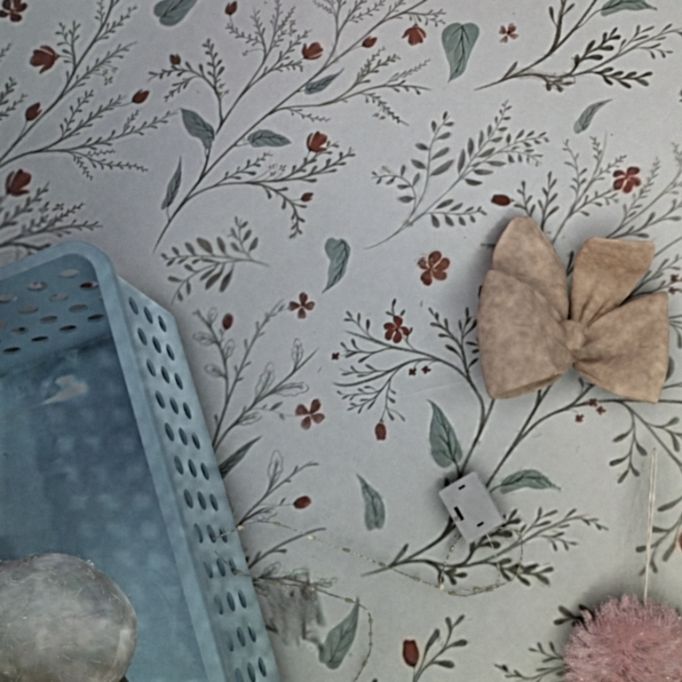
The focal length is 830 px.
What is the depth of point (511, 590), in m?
0.375
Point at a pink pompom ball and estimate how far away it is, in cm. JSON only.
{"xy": [629, 648], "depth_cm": 32.7}
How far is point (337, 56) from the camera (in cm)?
44.4
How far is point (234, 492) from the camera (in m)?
0.399
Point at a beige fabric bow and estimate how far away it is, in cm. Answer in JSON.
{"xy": [630, 358], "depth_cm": 36.9}
